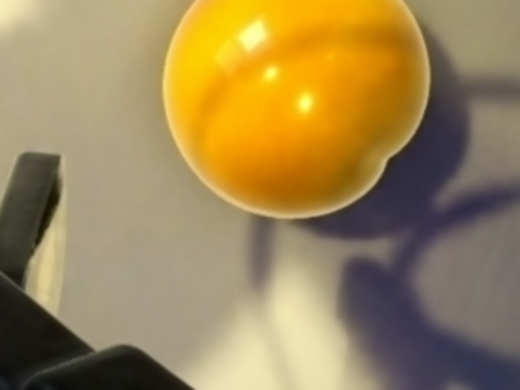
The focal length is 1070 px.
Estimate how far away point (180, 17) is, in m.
0.270
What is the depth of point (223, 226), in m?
0.293
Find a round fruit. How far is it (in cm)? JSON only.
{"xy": [333, 45], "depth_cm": 22.1}
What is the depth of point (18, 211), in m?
0.135
